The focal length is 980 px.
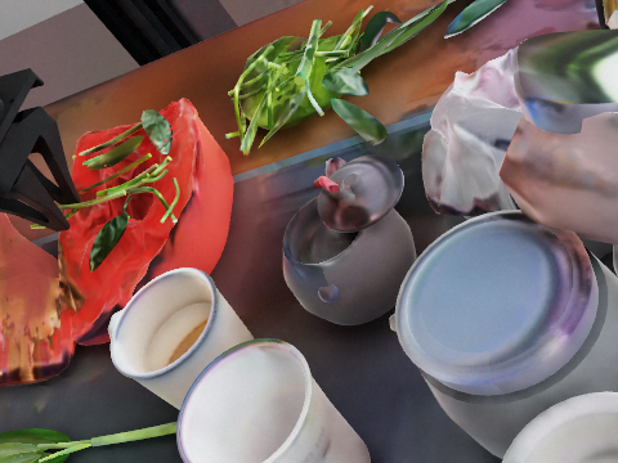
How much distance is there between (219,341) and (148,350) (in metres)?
0.069

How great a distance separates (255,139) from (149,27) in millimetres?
528

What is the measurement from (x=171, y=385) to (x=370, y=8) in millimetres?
358

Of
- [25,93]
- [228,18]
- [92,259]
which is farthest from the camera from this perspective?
[228,18]

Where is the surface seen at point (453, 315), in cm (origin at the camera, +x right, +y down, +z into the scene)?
(6.6, 3.8, 44.6)

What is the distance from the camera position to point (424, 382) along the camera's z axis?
55.3cm

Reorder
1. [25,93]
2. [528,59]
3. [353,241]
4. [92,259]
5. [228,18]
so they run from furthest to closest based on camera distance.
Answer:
[228,18] > [92,259] > [25,93] > [353,241] > [528,59]

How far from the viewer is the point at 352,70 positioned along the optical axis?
27.92 inches

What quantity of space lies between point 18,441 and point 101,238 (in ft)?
0.512

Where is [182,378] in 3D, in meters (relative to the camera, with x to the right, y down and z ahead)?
(-0.075, 0.088, 0.580)

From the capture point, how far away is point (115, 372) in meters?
0.692

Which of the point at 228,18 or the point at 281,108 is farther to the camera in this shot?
the point at 228,18

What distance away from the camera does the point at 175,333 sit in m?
0.627

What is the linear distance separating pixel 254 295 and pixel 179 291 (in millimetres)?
60

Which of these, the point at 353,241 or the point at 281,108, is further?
the point at 281,108

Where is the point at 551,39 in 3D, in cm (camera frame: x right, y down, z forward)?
(11.8, -9.4, 47.8)

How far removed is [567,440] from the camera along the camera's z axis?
0.429 meters

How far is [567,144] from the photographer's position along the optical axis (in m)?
0.424

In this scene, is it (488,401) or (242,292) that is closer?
(488,401)

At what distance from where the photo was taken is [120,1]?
119.9cm

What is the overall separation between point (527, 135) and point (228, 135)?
1.120 feet

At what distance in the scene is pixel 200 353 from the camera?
0.574 m

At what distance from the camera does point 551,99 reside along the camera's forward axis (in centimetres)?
42.3
